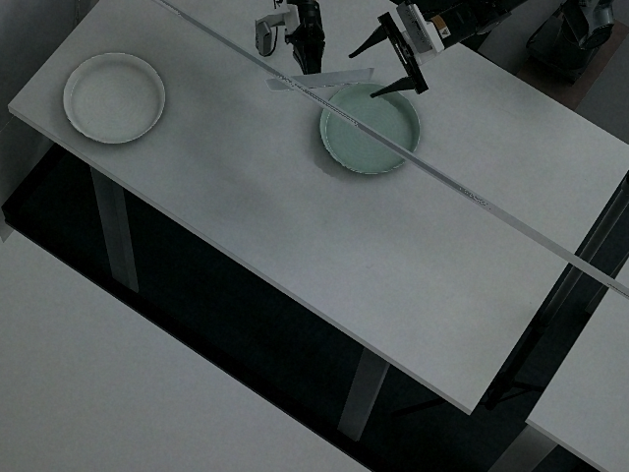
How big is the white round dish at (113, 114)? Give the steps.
Actual size ~ 18.5 cm
Opposite edges: (63, 98), (165, 98)
Size in the image = 165 - 63 = 102 px
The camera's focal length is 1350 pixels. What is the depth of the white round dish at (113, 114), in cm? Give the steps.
Distance from the camera = focal length * actual size / size in the image = 1350 * 18.5 / 102 = 244.9 cm
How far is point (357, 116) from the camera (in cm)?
249.5
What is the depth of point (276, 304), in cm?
313.1
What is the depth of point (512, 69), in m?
2.601
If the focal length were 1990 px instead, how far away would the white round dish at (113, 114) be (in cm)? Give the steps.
Distance from the camera = focal length * actual size / size in the image = 1990 * 18.5 / 102 = 360.9 cm
